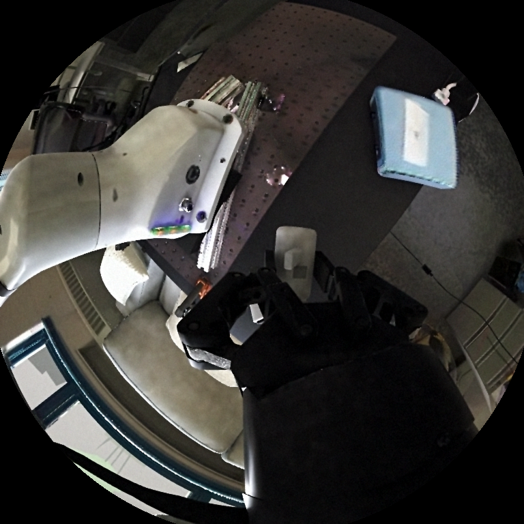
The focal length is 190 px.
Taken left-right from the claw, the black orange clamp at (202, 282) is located one hundred twenty-nine millimetres to the left.
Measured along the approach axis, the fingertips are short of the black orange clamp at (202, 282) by one hundred thirty-three millimetres.
